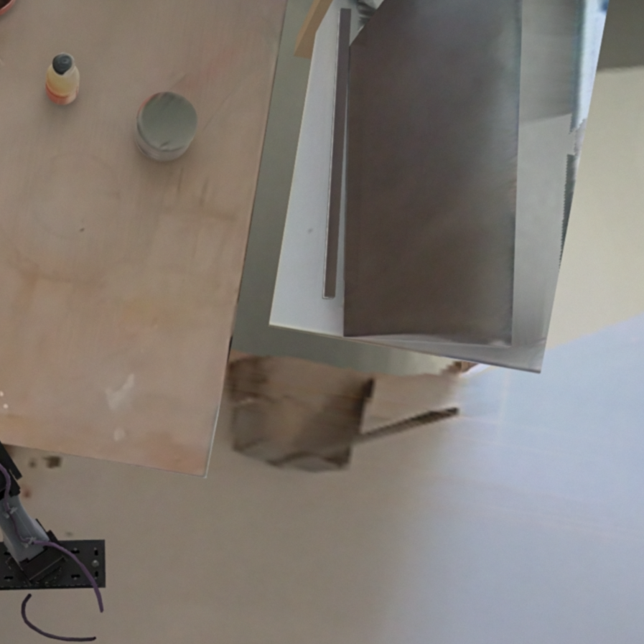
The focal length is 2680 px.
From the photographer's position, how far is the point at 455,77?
4629mm

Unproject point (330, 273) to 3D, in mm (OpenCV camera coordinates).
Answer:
(15, -83, 4577)

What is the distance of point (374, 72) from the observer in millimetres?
4625

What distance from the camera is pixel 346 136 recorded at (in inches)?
182.98

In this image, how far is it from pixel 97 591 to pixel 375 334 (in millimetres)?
659

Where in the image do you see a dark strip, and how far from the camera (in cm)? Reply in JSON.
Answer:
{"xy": [341, 118], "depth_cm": 461.0}

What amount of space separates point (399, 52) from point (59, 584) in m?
1.08

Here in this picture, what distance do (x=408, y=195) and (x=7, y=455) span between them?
3.015 ft

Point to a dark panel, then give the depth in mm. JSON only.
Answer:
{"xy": [426, 28], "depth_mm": 4628}

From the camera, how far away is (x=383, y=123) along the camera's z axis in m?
4.62

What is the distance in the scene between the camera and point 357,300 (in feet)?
15.07

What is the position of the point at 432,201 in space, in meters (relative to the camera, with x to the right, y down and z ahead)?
(0.190, -0.208, 4.609)

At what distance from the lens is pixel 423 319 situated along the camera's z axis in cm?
459.3

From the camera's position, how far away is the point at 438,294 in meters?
4.60

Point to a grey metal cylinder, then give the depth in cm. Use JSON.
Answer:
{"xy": [158, 117], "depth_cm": 446.4}

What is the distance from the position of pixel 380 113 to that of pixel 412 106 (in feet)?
0.19

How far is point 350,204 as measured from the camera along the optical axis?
460.6 cm
